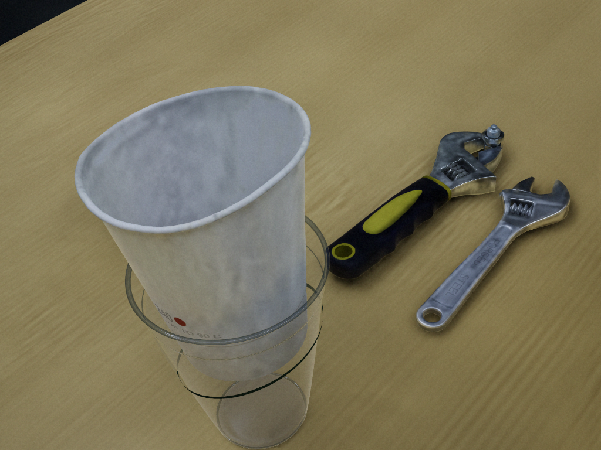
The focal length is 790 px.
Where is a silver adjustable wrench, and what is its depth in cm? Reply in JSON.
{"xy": [526, 214], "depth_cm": 49.9}
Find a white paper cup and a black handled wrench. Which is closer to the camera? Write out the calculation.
White paper cup: at (236, 255), depth ~ 29.1 cm
Black handled wrench: at (386, 224), depth ~ 48.7 cm
Compare the depths: 29.1 < 48.7
Closer to the camera: white paper cup
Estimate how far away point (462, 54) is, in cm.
66.1
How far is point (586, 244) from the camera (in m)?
0.48
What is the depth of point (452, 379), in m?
0.42
